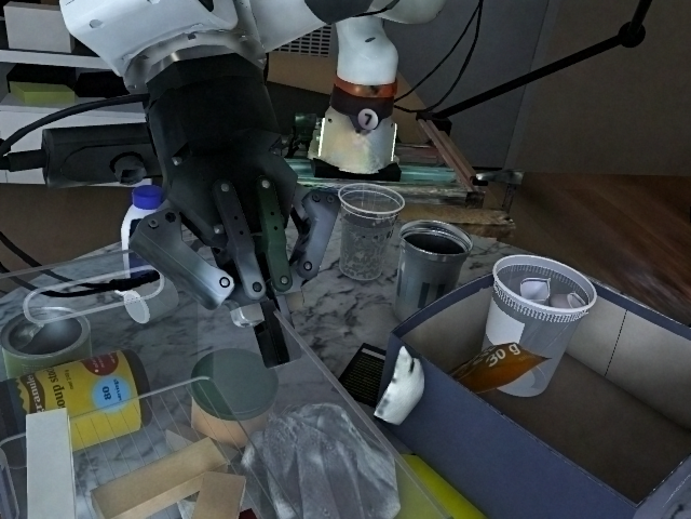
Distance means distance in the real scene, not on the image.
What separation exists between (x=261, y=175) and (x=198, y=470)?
0.18 metres

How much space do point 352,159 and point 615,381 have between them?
2.060 ft

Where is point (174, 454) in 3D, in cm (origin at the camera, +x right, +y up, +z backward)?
(-10.6, -12.1, -39.2)

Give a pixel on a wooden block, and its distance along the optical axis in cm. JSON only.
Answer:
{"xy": [158, 490], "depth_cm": 37.0}

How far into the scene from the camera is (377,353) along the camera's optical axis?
2.594ft

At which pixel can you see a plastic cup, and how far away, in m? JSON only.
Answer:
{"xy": [352, 197], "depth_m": 0.939}

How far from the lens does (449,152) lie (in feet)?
4.69

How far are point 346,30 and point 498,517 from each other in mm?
847

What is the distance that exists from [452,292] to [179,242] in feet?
1.45

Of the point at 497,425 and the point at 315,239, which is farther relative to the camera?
the point at 497,425

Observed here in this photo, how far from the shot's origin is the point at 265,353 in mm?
358

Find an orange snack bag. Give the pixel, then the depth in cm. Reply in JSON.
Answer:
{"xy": [497, 364], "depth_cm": 65.1}

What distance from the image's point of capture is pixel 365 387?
2.405 feet

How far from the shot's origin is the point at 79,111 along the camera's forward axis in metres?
0.35

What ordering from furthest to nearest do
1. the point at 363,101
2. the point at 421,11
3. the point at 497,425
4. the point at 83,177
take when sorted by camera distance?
1. the point at 363,101
2. the point at 421,11
3. the point at 497,425
4. the point at 83,177

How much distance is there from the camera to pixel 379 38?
1.14 metres

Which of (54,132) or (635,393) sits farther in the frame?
(635,393)

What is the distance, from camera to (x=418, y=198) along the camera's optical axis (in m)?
1.25

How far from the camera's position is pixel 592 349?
2.660 feet

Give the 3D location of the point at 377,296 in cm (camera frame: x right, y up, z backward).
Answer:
(4.6, -5.3, -90.4)
